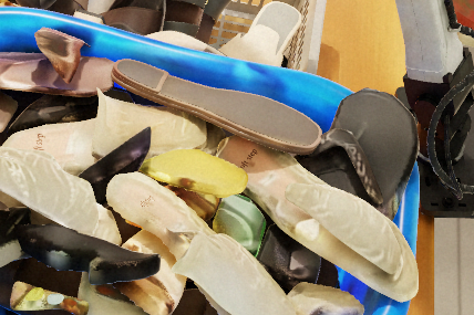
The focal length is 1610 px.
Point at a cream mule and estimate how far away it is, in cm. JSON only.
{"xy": [366, 241], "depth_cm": 163.5}
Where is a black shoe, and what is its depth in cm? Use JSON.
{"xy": [58, 255], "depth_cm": 160.4}
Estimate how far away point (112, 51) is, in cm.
182.8
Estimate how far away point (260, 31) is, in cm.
202.0
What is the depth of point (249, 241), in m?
1.684
